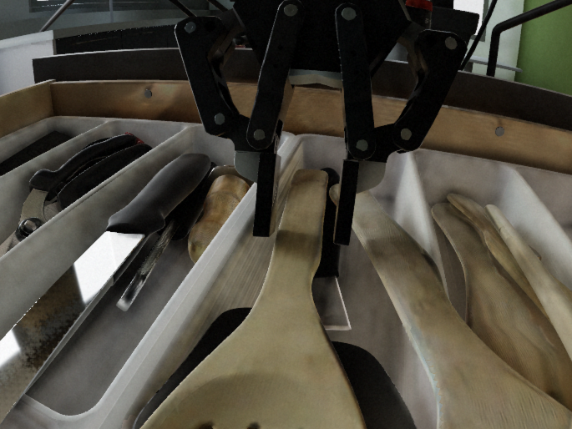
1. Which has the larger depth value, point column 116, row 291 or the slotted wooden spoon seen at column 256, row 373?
point column 116, row 291
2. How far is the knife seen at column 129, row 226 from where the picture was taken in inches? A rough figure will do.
7
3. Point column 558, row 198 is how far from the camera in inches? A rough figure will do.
11
